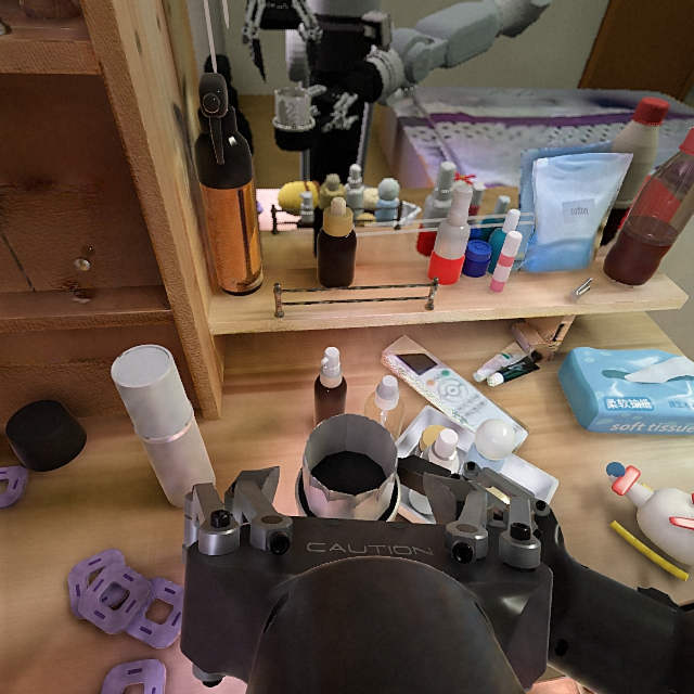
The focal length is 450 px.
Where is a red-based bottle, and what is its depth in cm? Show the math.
Position in the image: (446, 241)
Opposite edges: (440, 285), (457, 216)
Size in pixels = sqrt((457 - 440)^2 + (285 - 216)^2) = 71 px
Actual size ≈ 8.3 cm
Depth = focal length * actual size / size in pixels = 450 * 8.3 / 71 = 52.6 cm
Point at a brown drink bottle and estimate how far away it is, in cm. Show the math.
Position in the image: (641, 253)
Opposite edges: (633, 205), (679, 235)
Size in pixels = sqrt((679 - 633)^2 + (235 - 205)^2) = 55 px
Actual size ≈ 5.7 cm
Depth = focal length * actual size / size in pixels = 450 * 5.7 / 55 = 46.6 cm
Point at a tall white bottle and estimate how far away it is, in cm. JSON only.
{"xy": [187, 465], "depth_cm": 37.8}
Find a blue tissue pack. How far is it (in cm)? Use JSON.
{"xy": [602, 375], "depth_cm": 50.2}
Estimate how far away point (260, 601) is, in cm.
9.6
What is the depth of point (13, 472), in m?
0.43
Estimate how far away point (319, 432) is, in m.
0.26
